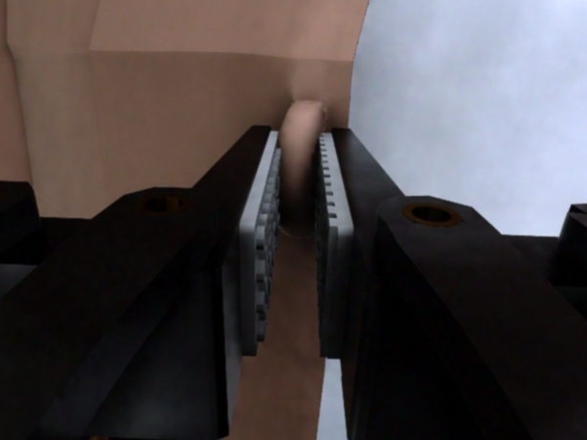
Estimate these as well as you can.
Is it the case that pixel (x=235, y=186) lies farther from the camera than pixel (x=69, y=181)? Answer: no
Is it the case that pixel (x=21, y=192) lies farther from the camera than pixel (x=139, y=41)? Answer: no
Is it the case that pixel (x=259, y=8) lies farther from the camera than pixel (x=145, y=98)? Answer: no
